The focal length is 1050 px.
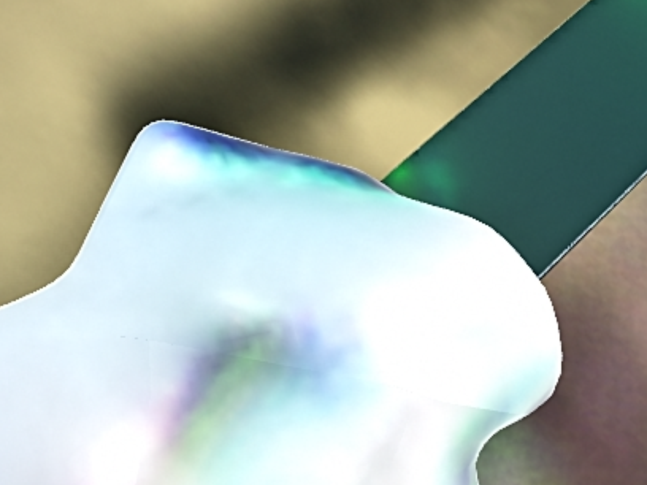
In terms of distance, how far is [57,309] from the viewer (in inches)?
6.19

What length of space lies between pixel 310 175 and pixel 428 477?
0.183 feet

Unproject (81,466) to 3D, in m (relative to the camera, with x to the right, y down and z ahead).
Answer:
(-0.031, 0.029, 0.135)

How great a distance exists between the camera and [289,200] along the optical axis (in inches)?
6.74

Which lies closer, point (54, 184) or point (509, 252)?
point (509, 252)

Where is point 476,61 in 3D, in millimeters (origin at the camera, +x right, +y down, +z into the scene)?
(32, -38, 222)

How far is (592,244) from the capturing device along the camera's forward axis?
216mm

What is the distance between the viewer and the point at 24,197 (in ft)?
0.63

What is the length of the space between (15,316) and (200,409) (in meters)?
0.04

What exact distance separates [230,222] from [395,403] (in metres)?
0.04

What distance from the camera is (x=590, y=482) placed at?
19.9 cm

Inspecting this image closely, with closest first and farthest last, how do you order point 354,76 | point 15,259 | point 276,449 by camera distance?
point 276,449
point 15,259
point 354,76

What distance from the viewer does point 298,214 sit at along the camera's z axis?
0.17m

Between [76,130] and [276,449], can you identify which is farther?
[76,130]

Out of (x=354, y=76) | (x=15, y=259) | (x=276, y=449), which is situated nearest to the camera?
(x=276, y=449)

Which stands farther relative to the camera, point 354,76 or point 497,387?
point 354,76

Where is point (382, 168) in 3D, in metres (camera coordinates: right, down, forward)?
(0.012, -0.015, 0.209)

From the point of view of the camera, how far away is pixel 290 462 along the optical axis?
14.5cm

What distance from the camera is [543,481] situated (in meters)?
0.20

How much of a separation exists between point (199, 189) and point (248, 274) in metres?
0.03

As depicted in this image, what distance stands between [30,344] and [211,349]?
3.2 cm

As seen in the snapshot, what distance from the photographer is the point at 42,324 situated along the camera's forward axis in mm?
155

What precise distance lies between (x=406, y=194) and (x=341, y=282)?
67 millimetres
